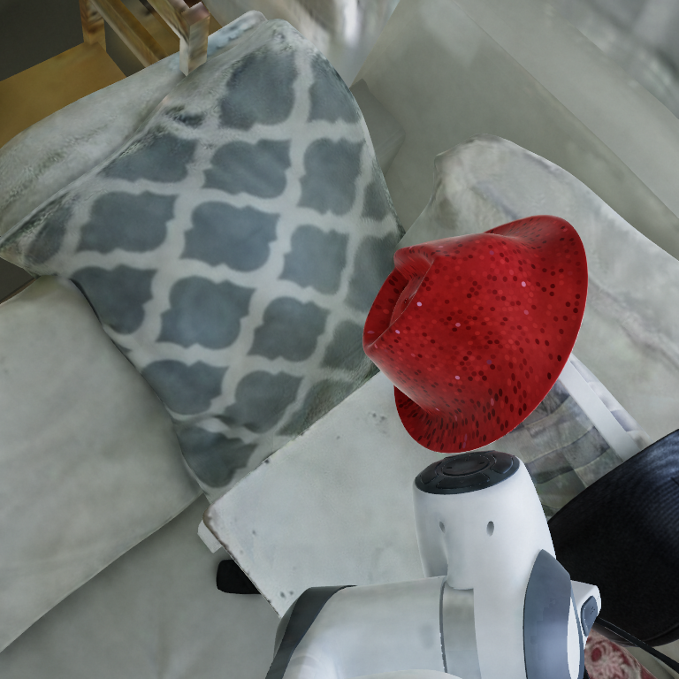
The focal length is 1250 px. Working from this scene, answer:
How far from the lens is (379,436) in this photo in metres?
1.189

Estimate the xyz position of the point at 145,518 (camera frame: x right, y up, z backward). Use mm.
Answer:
(-212, -195, -1360)

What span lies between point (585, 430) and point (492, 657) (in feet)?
1.010

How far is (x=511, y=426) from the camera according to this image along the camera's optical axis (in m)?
0.967

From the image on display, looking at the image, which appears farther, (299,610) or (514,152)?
(514,152)

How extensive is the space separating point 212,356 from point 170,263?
10.5 cm

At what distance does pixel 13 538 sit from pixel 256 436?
0.271 m

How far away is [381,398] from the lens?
119.7cm

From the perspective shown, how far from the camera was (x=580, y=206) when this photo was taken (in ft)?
4.003

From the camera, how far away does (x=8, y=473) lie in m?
1.219

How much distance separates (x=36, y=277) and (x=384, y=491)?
16.92 inches

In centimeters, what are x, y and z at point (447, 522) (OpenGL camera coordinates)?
(6.6, -11.2, -76.3)

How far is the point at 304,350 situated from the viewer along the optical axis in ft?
4.407

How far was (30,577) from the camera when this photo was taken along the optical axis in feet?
4.207

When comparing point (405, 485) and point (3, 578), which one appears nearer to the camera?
point (405, 485)

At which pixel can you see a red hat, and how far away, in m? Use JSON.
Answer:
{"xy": [455, 382], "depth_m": 1.004}

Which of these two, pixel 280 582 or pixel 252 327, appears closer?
pixel 280 582

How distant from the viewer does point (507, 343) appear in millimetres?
947
